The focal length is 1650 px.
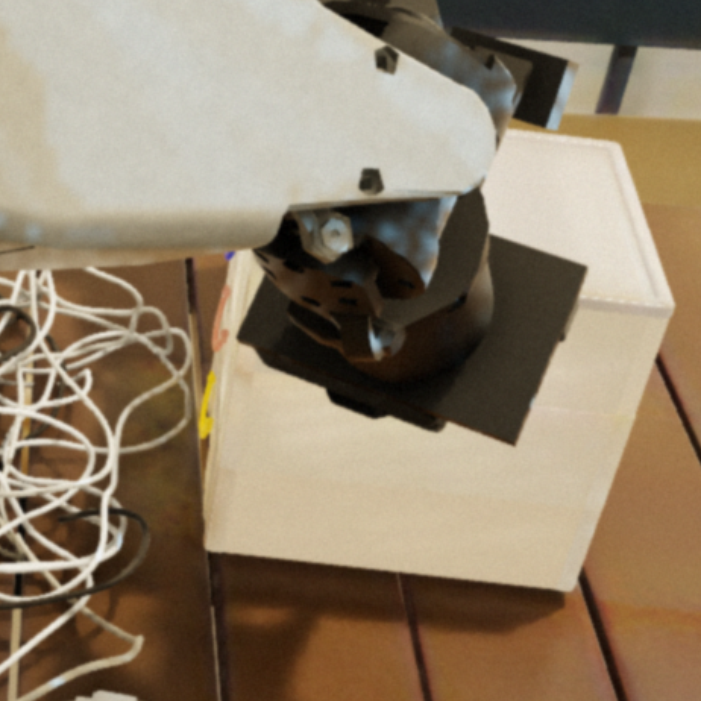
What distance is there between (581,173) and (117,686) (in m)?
0.296

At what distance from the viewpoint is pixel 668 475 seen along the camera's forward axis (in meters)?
0.835

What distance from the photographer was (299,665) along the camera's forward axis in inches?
27.01

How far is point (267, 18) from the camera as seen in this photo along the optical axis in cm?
38.7

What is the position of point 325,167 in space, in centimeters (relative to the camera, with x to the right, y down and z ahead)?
(-0.6, -4.4, 39.4)

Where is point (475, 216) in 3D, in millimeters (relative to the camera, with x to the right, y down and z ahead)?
(37, -40, 500)

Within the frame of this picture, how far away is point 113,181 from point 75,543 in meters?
0.378

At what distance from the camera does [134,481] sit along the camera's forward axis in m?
0.759

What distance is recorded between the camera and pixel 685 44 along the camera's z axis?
1.874 meters

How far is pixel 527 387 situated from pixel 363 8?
0.165 meters

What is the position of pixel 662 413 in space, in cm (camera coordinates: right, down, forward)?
(16.1, 3.3, 87.7)

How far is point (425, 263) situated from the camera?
43.3cm

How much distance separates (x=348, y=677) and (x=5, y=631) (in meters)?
0.143

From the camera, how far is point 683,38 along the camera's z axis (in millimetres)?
1869

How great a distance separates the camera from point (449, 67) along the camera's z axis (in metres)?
0.427

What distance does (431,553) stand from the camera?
72.3 centimetres
